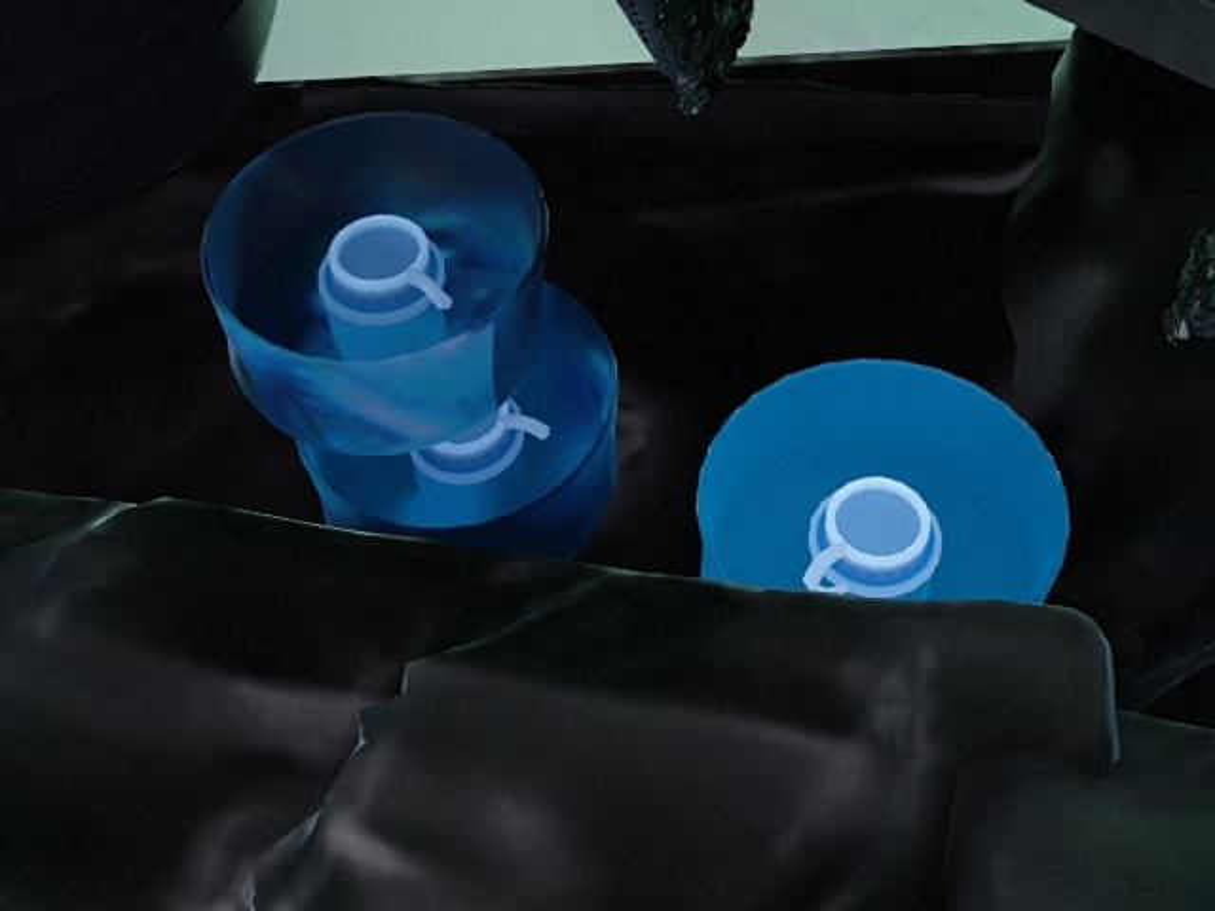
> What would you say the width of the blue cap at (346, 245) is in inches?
2.1 in.
